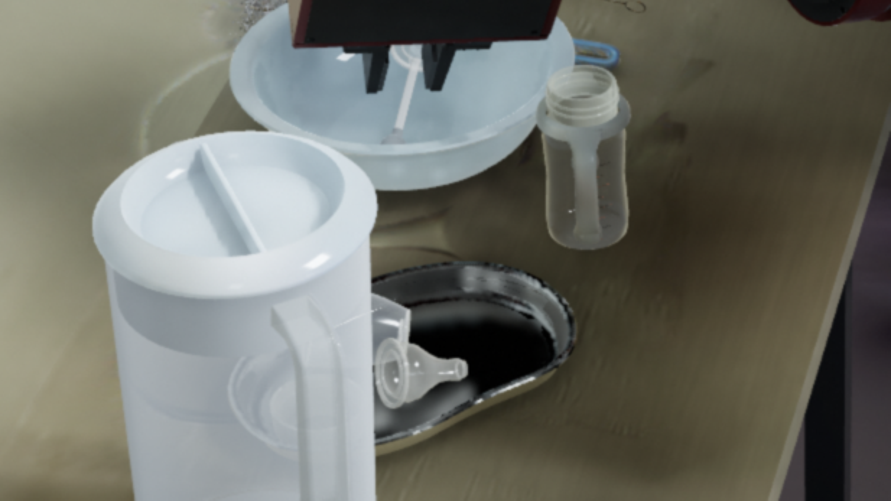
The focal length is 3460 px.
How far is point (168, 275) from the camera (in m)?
1.594
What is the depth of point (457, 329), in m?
1.906
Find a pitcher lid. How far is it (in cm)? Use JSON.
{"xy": [165, 218], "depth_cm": 164.8}
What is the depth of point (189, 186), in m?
1.670
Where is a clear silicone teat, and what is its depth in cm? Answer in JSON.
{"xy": [420, 371], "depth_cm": 183.6}
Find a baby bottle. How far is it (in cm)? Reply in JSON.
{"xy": [575, 186], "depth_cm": 190.7}
